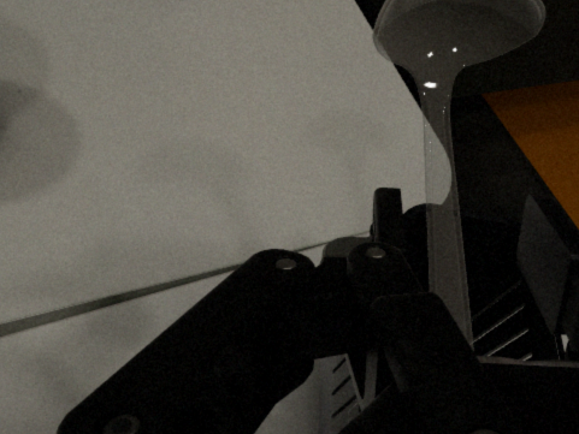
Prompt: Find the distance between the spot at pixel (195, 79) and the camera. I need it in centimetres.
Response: 39.0 cm

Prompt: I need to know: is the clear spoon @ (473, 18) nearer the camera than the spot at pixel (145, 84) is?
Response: yep

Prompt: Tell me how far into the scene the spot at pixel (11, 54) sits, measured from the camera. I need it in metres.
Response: 0.369 m

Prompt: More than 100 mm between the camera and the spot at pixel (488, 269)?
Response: yep

